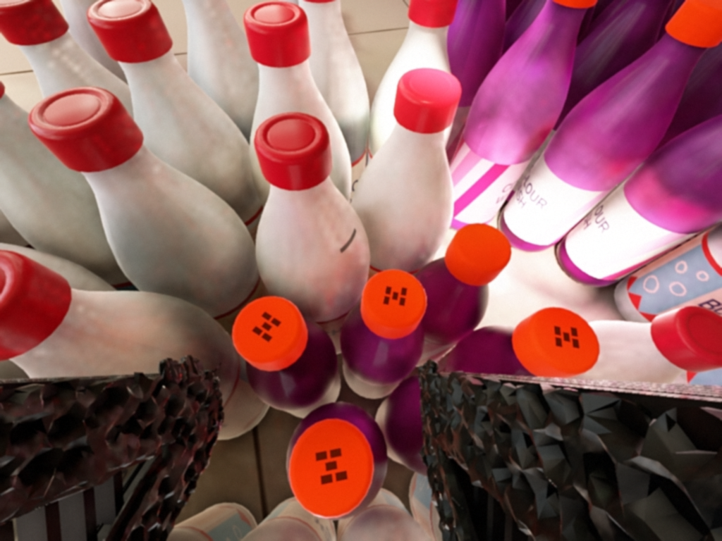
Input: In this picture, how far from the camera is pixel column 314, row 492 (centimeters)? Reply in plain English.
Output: Measured from the camera, pixel column 314, row 492 is 10.2 cm away.
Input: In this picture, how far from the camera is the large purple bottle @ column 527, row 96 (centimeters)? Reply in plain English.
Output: Measured from the camera, the large purple bottle @ column 527, row 96 is 22.2 cm away.
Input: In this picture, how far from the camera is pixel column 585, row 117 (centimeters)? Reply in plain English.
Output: Measured from the camera, pixel column 585, row 117 is 23.2 cm away.
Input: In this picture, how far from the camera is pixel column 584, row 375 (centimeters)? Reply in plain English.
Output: Measured from the camera, pixel column 584, row 375 is 18.3 cm away.
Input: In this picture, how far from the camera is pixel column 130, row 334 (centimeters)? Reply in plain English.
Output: Measured from the camera, pixel column 130, row 334 is 11.5 cm away.
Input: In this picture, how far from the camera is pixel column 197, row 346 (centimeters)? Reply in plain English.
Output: Measured from the camera, pixel column 197, row 346 is 14.1 cm away.
